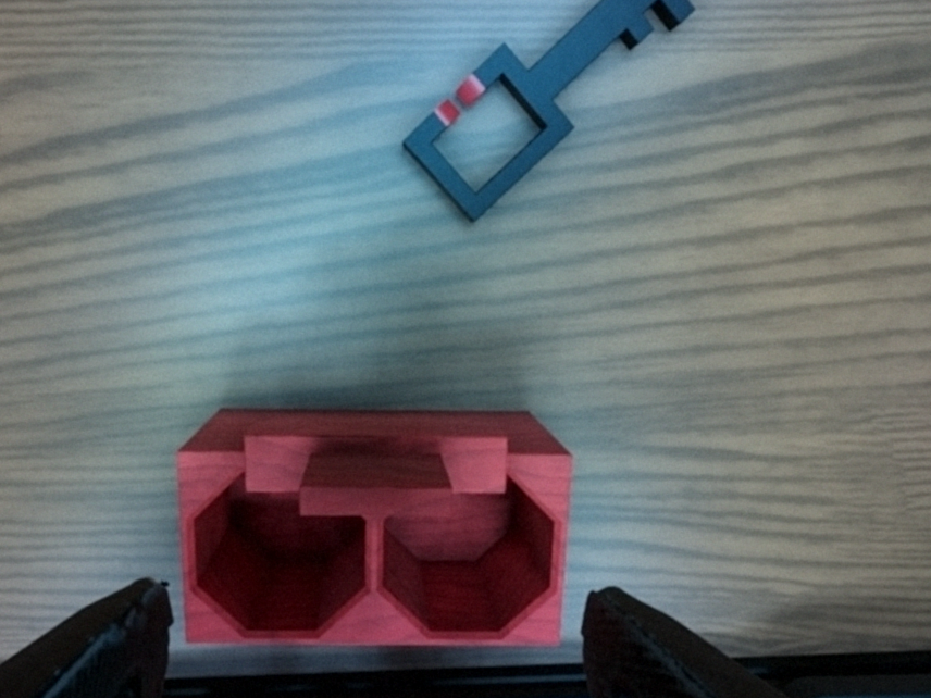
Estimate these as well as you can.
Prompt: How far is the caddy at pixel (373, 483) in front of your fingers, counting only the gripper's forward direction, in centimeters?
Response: 3.3

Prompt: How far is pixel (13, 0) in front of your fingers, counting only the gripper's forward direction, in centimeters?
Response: 14.4

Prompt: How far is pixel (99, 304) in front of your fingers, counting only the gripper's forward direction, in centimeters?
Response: 12.3

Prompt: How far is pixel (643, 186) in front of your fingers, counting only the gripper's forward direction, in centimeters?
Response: 13.4

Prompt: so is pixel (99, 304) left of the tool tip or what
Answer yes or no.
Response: yes

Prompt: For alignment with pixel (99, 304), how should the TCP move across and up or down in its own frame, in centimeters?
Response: left by 9.0, then up by 1.0

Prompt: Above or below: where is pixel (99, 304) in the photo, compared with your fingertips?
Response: above

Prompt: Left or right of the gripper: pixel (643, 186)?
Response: right

